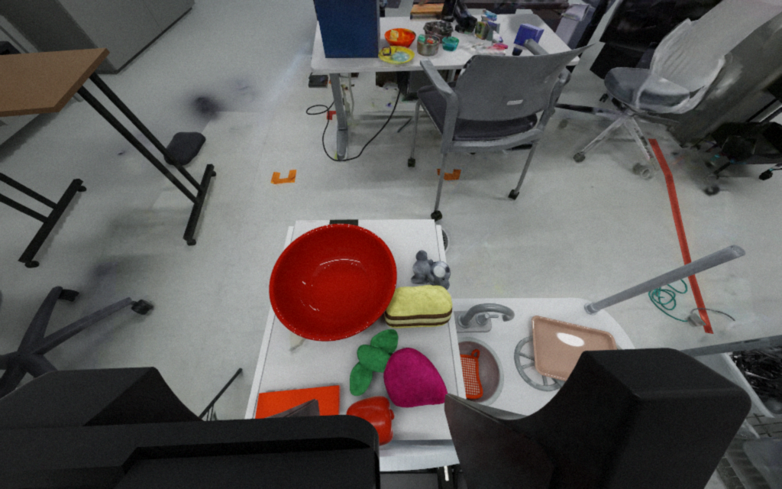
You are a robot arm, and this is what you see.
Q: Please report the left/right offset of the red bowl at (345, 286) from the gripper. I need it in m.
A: Left by 0.052 m
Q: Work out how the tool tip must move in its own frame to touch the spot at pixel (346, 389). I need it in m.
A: Left by 0.043 m, down by 0.130 m, forward by 0.127 m
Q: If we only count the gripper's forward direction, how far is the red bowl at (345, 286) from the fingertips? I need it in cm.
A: 22.3 cm
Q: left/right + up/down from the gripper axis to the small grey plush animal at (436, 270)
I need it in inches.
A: Right by 2.9 in, down by 0.4 in
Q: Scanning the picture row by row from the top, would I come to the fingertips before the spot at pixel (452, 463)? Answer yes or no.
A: Yes
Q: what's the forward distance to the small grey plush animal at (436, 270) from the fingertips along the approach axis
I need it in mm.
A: 200 mm
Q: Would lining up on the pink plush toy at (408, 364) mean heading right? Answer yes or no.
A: Yes
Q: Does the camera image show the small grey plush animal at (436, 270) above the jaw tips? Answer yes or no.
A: Yes
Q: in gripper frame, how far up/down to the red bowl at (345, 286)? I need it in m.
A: Down by 0.043 m
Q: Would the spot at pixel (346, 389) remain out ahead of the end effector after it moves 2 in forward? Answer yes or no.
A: Yes
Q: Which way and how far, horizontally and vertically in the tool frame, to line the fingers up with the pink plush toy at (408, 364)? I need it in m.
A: Right by 0.029 m, down by 0.089 m
